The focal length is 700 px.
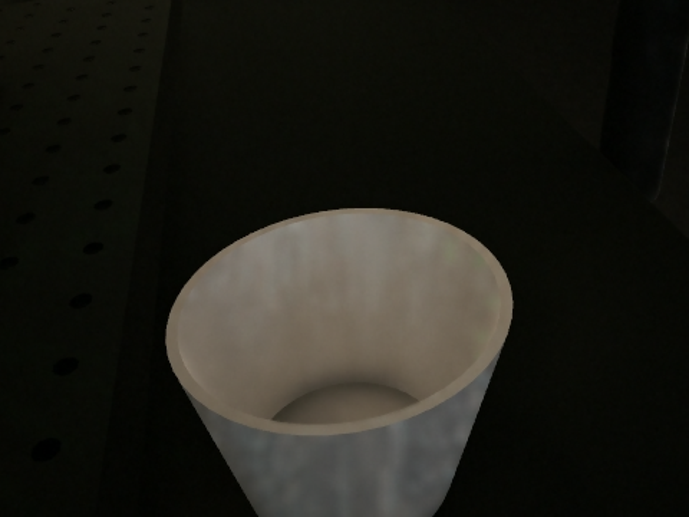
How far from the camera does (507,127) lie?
26.8 centimetres

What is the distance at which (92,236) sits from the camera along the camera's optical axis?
0.693 feet

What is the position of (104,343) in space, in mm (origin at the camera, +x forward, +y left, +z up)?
(171, 59, -21)

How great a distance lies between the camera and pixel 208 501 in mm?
147

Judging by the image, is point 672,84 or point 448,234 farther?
point 672,84

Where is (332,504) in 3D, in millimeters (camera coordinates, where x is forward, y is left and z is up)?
(117, 2, -41)

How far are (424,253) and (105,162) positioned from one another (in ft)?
0.50

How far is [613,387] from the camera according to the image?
162 mm

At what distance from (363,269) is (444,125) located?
0.14m

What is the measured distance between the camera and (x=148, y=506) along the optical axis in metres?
0.15

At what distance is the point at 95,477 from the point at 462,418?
7.5cm

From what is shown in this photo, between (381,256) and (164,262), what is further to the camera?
(164,262)

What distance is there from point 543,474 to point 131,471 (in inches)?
3.42

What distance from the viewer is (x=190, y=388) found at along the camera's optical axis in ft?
0.36

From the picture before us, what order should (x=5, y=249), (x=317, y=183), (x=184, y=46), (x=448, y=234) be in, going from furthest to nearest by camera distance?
(x=184, y=46), (x=317, y=183), (x=5, y=249), (x=448, y=234)

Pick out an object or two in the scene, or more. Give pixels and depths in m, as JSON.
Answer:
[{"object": "white cup", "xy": [381, 422], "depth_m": 0.101}]

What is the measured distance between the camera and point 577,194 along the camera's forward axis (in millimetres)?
227

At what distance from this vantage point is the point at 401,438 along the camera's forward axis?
10.5 cm
